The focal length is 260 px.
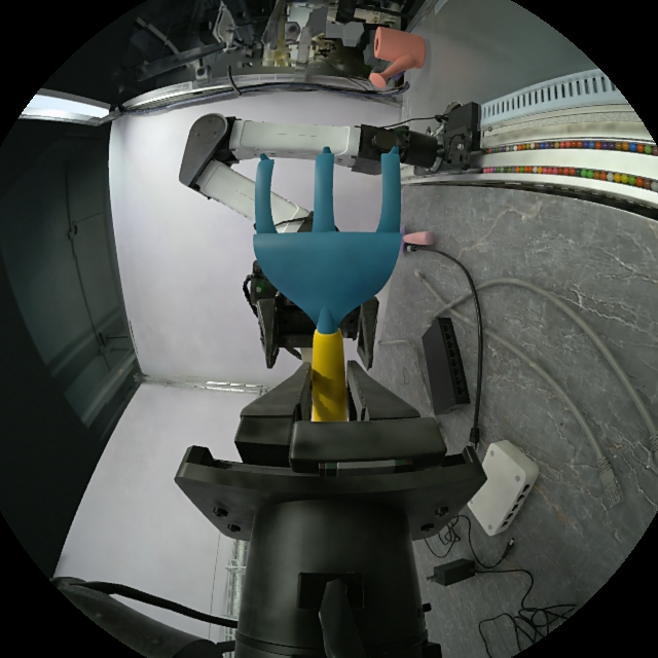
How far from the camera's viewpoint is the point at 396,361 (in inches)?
25.11

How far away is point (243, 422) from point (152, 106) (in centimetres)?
92.8

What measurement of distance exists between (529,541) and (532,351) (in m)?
0.208

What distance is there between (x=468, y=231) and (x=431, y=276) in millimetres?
137

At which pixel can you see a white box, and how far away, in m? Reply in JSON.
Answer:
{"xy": [518, 474], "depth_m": 0.178}

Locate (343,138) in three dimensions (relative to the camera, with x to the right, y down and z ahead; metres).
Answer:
(0.022, -0.282, 0.310)

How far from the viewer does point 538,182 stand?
0.596 ft

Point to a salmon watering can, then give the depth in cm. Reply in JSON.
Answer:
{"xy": [402, 47], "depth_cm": 31.0}

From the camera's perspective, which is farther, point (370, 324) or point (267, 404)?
point (370, 324)

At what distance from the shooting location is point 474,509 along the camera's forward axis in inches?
9.00

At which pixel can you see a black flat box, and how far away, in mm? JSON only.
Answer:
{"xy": [443, 336], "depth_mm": 364}

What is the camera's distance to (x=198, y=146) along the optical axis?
11.07 inches

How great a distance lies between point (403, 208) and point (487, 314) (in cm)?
41.1

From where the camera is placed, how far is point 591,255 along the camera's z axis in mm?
130

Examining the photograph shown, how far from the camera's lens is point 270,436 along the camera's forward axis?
79 mm

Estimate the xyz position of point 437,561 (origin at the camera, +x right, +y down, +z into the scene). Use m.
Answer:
(0.189, 0.405, 0.292)

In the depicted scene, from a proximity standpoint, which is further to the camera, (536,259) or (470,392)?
(470,392)

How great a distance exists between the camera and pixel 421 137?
12.34 inches

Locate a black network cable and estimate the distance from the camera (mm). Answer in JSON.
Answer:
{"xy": [475, 432], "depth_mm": 277}

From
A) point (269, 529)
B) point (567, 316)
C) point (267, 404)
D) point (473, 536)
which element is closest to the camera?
point (269, 529)

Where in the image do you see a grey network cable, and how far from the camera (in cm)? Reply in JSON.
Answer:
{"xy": [549, 376], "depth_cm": 17.8}

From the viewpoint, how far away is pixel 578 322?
0.144 metres
